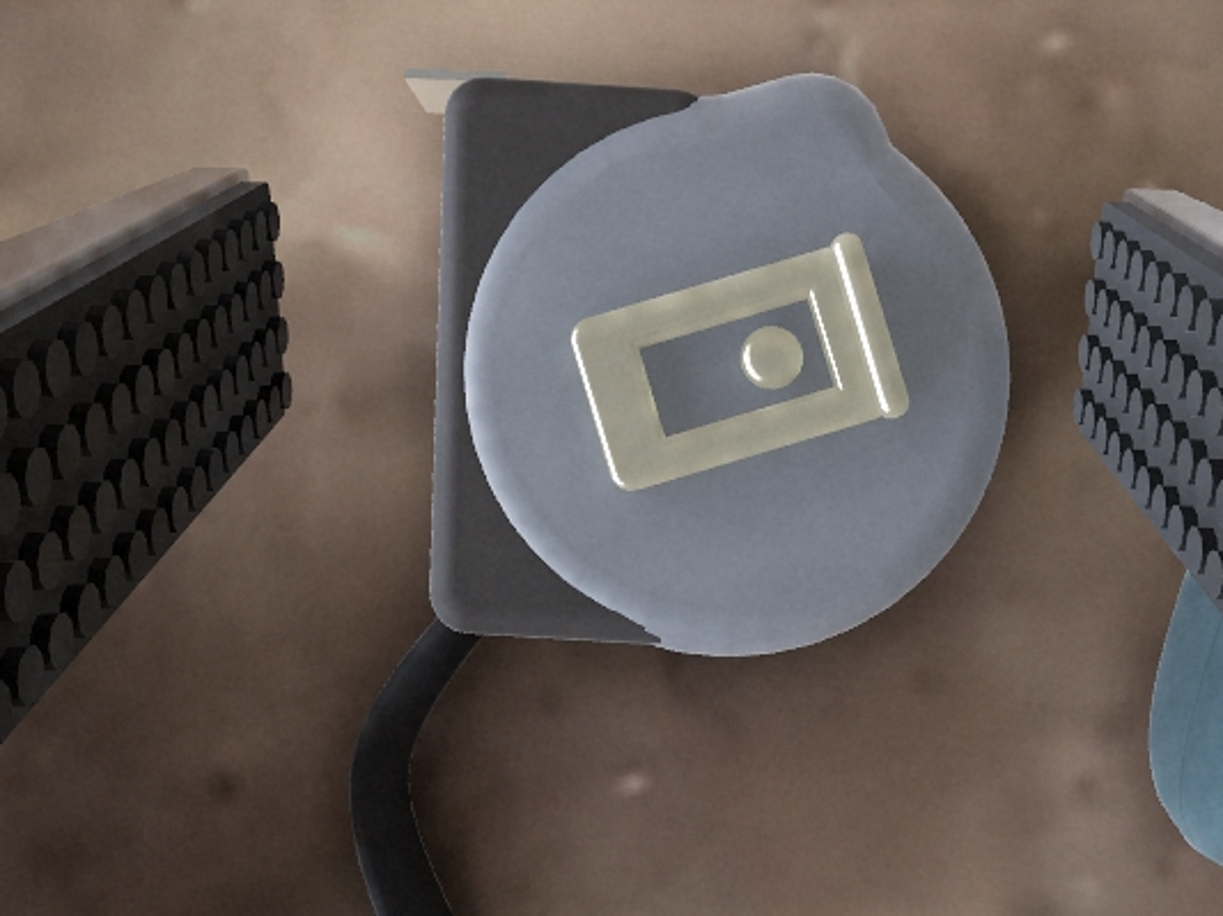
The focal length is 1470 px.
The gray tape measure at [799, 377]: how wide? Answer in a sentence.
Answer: Measured across, the gray tape measure at [799, 377] comes to 5.6cm.
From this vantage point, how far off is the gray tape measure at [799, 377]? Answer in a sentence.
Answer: In this image, the depth of the gray tape measure at [799, 377] is roughly 14.2cm.
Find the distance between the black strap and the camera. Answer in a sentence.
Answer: The distance from the camera to the black strap comes out to 16.0cm.
